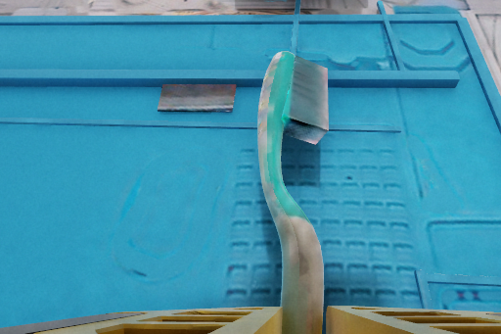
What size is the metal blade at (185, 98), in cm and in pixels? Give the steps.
True span ≈ 3.3 cm
Opposite edges: (159, 98), (234, 98)
Apparent span = 234 − 159 = 75 px
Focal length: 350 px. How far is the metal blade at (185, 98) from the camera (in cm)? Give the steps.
Distance from the camera = focal length × true span / apparent span = 350 × 3.3 / 75 = 15.4 cm
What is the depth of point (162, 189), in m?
0.132
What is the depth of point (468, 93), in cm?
15.8
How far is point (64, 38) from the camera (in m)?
0.178
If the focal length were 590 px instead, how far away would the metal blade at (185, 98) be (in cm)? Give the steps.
Distance from the camera = focal length × true span / apparent span = 590 × 3.3 / 75 = 26.0 cm
